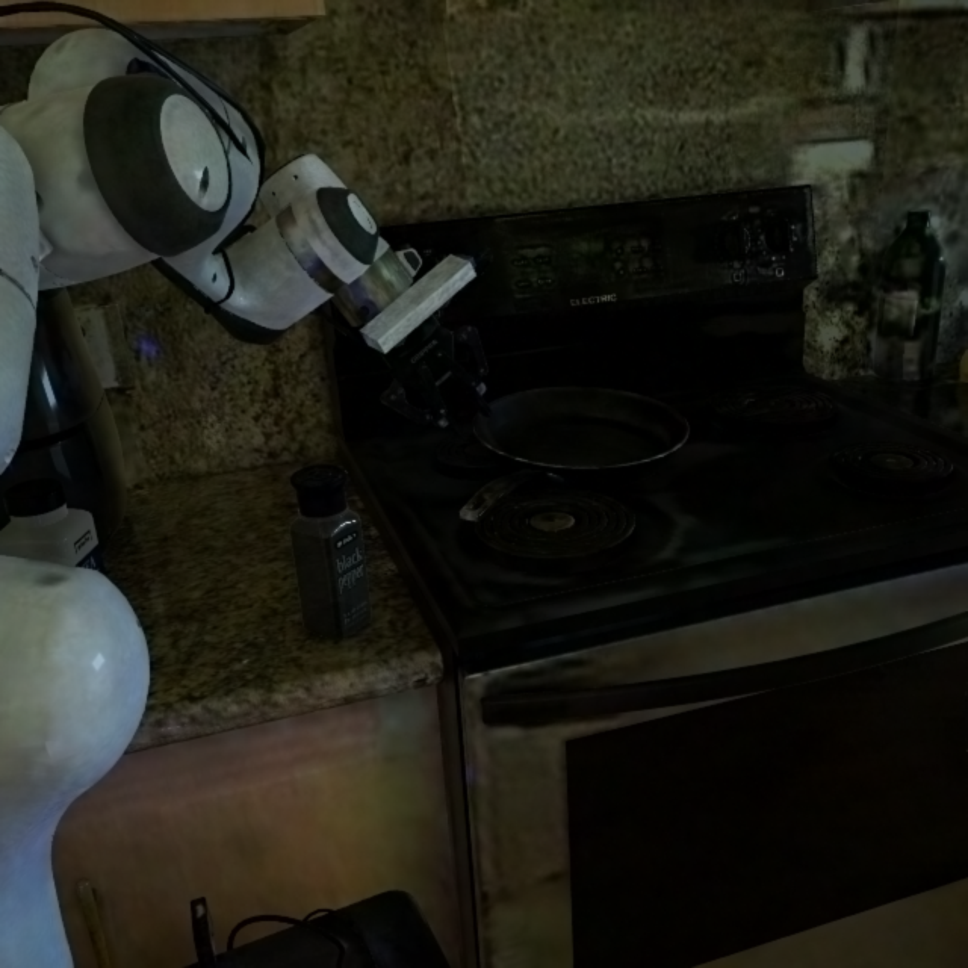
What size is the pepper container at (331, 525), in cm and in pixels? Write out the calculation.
Real size ≈ 17.8 cm
Opposite edges: (317, 464), (339, 641)
Apparent size = sqrt((339 - 317)^2 + (641 - 464)^2) = 178 px
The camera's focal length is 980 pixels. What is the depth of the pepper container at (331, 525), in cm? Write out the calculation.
Distance = focal length * real size / apparent size = 980 * 17.8 / 178 = 98.0 cm
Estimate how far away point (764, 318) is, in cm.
154.9
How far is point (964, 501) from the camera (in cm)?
110.9
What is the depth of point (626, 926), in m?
1.083
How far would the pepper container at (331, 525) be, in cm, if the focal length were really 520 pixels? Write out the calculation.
Distance = focal length * real size / apparent size = 520 * 17.8 / 178 = 52.0 cm
